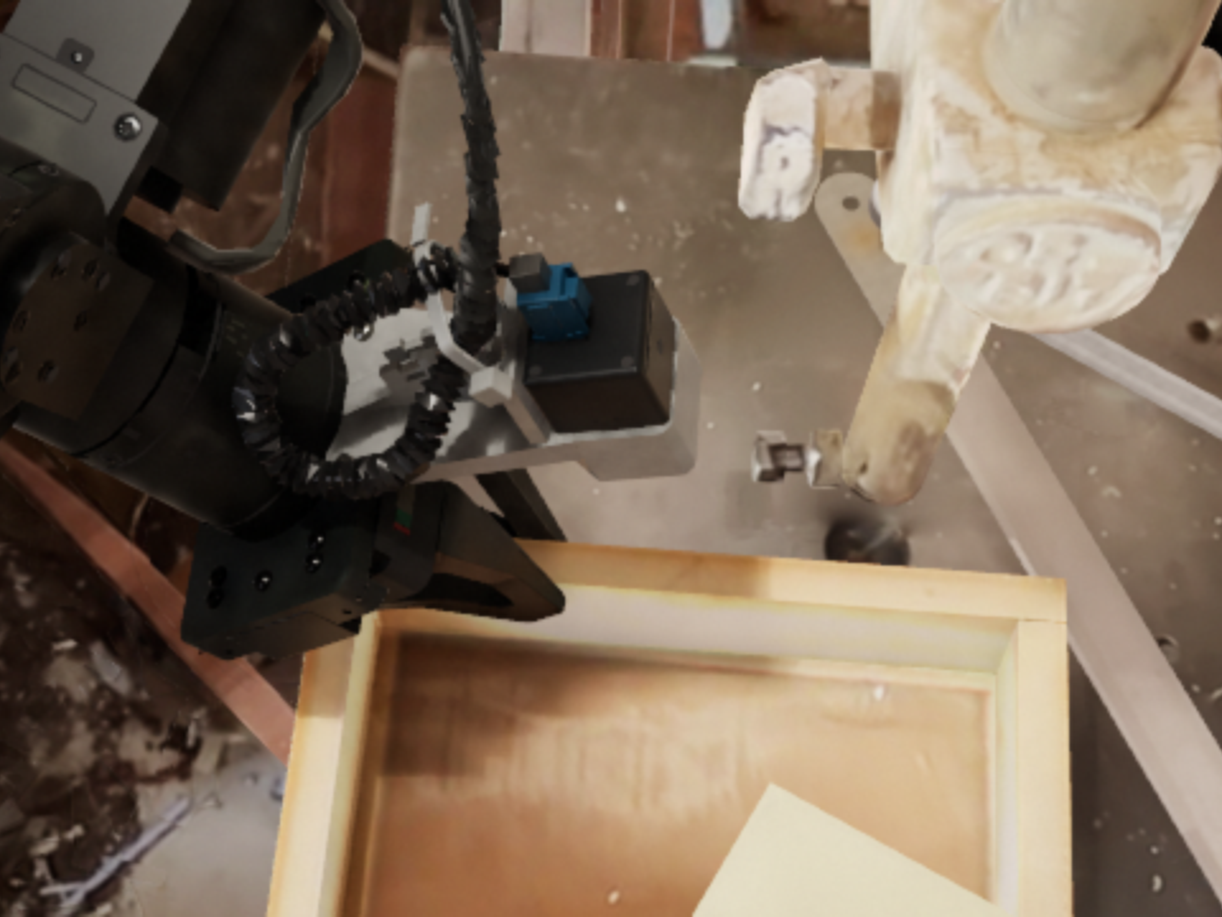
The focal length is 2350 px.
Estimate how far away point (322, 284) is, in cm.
62.4
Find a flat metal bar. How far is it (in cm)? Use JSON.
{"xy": [1037, 538], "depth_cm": 72.6}
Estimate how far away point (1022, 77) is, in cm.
49.2
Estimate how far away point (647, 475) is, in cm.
56.5
